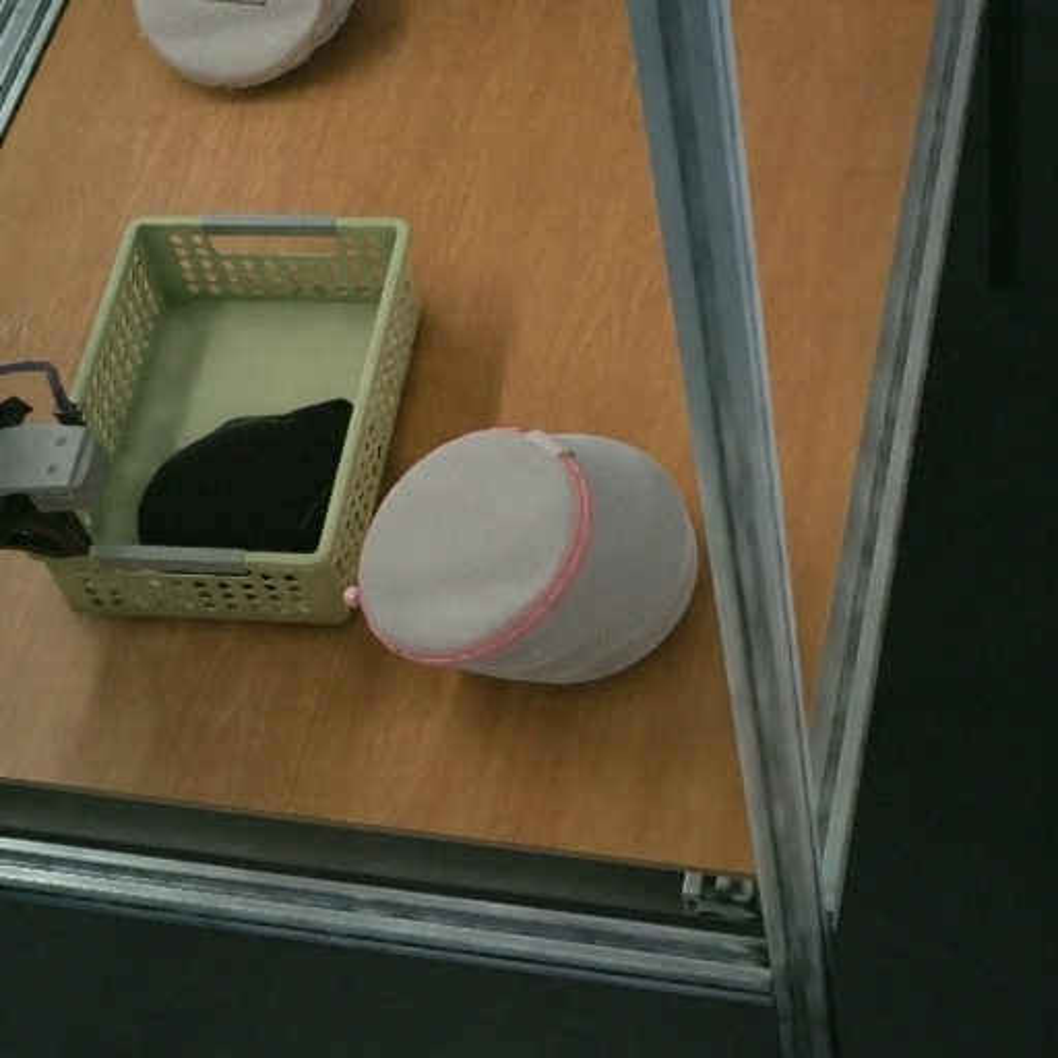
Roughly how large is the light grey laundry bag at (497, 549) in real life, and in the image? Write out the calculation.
True size ≈ 20.6 cm
Edge pixels: (367, 531), (696, 577)
Size in the image = √((696 - 367)² + (577 - 531)²) = 332 px
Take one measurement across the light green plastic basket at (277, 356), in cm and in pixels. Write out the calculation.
True size ≈ 21.4 cm
Edge pixels: (76, 377), (386, 450)
Size in the image = √((386 - 76)² + (450 - 377)²) = 318 px
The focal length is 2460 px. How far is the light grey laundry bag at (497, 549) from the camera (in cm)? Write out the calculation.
Distance from the camera = focal length × true size / size in the image = 2460 × 20.6 / 332 = 152.6 cm
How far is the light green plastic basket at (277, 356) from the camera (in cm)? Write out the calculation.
Distance from the camera = focal length × true size / size in the image = 2460 × 21.4 / 318 = 165.5 cm
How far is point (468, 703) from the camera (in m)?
1.550
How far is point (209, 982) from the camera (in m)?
2.320
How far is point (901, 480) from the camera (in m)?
1.615
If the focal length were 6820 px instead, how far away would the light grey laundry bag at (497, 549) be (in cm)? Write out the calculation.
Distance from the camera = focal length × true size / size in the image = 6820 × 20.6 / 332 = 423.2 cm
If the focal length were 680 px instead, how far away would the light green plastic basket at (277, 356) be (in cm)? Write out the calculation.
Distance from the camera = focal length × true size / size in the image = 680 × 21.4 / 318 = 45.8 cm
